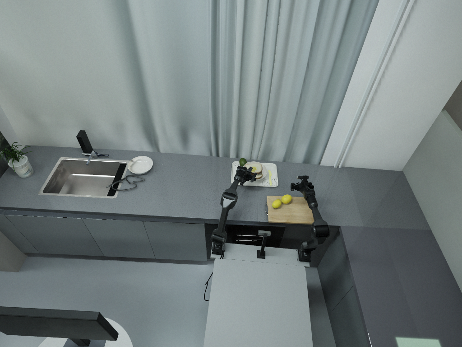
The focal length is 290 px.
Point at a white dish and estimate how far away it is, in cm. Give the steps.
Position in the image: (143, 167)
Edge pixels: (127, 165), (152, 165)
Apparent span = 152 - 127 = 25 px
Physical span ≈ 19.3 cm
Distance = focal length · physical span / apparent span = 290 · 19.3 / 25 = 223.9 cm
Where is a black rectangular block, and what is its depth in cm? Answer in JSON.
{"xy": [86, 146], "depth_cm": 243.9}
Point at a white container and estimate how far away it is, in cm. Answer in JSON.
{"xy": [21, 170], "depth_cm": 224.8}
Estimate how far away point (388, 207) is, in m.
2.216
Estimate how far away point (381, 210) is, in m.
2.197
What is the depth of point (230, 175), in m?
2.387
